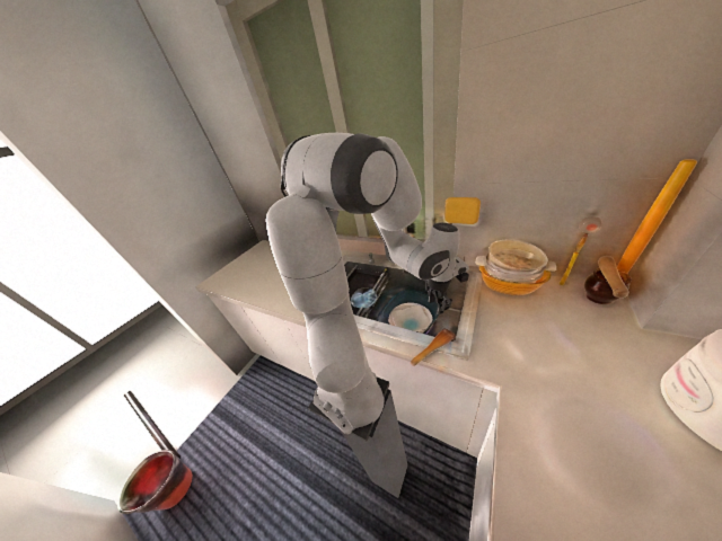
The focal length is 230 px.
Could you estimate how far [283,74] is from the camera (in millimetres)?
1046

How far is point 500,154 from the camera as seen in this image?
0.809m

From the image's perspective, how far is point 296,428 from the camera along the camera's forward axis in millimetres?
1439

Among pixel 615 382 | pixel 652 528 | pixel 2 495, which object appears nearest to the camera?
pixel 652 528

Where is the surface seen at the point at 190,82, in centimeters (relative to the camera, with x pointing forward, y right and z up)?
(123.2, -91.2, 100.3)

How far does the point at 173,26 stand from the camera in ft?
3.547

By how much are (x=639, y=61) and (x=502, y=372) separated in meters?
0.879

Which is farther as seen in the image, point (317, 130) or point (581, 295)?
point (317, 130)

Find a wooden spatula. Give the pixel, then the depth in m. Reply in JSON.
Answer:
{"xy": [439, 339], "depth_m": 0.821}

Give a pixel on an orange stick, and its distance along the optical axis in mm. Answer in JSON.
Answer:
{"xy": [637, 240], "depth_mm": 740}

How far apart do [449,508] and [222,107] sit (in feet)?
7.458

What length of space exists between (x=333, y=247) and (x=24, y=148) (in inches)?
55.83

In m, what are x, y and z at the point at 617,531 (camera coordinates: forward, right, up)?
(0.439, 0.489, -0.497)

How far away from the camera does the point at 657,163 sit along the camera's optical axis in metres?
0.657

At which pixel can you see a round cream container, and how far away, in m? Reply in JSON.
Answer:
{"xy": [512, 265], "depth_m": 0.923}

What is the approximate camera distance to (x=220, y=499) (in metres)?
1.231

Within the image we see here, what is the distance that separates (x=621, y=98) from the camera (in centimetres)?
61.7

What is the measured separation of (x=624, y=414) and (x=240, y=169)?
1.942 m

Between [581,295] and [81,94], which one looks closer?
[581,295]

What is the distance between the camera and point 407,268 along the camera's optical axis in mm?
661

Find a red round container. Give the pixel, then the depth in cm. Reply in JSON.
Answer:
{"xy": [144, 493], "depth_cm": 120.6}
